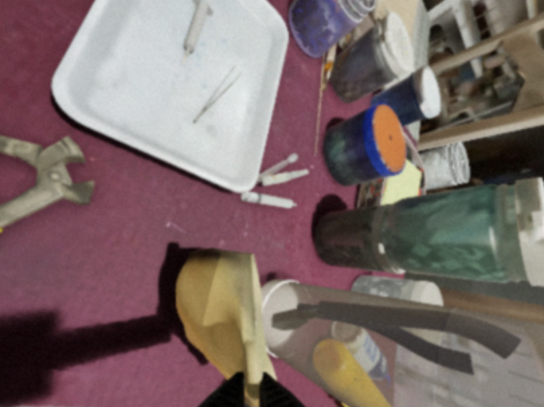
> What planar nudge makes the fingers point straight at the white tray at (100, 66), in centimeters?
14.8 cm to the left, 26.0 cm up
> how much distance between gripper fingers and the tall translucent container at (344, 357)
[centimeters]
roughly 8.5 cm
> After a 12 cm push forward along its pointing axis, is the end effector still shy of the white tray at (100, 66)?
no
